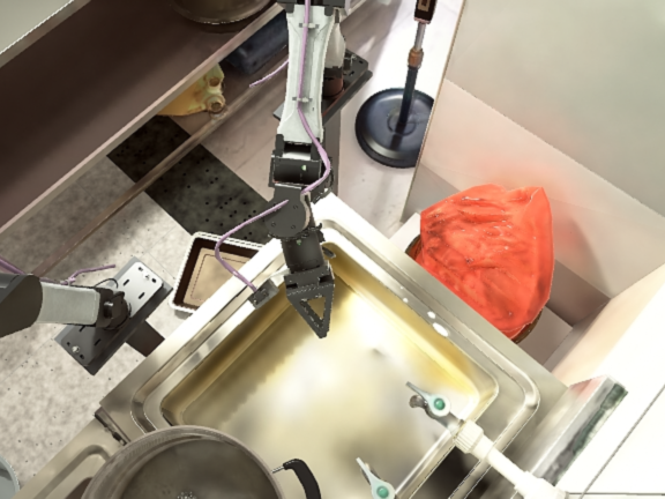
Depth to point (552,14), please. (Unit: feet) -> 4
depth from camera for point (189,236)
(Unit: feet) -> 7
What's the camera's distance to point (568,395) (feet)? -> 3
camera distance: the tap lever @ (378,492) less than point (637,490)? -> no
